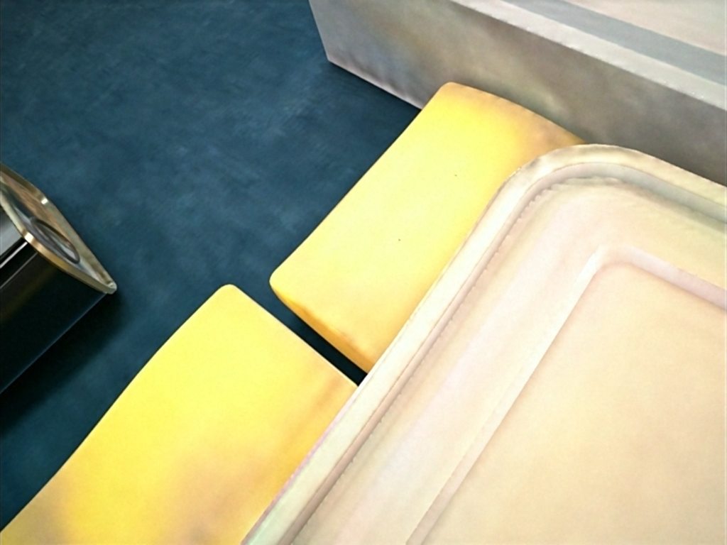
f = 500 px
If I'm looking through this camera, how far away is the point at (720, 94)? Roughly is fine. Say it as you would aloud.
Answer: Fourteen centimetres.
Judge whether the point at (347, 538) lies more than 15 centimetres away from the camera.
Answer: No.
Is the point at (668, 105) farther from the camera than the point at (432, 437), or is it the other way around?
Answer: The point at (668, 105).
how far the point at (126, 424) from the point at (668, 105)
Roughly is fine. Say it as you would aloud.
Answer: Nineteen centimetres.
does the point at (126, 424) sit further than 31 centimetres away from the lens
Answer: No.
Distance, the point at (432, 437) to the point at (647, 532)? Roughly is fine. Say it as you would aloud.
Answer: Five centimetres.
Of the two, the point at (647, 532) and the point at (96, 429), which is closest to the camera?
Answer: The point at (647, 532).
how far between the point at (96, 429) and the point at (720, 94)
Roughly is fine. Say it as you would aloud.
Answer: Twenty centimetres.
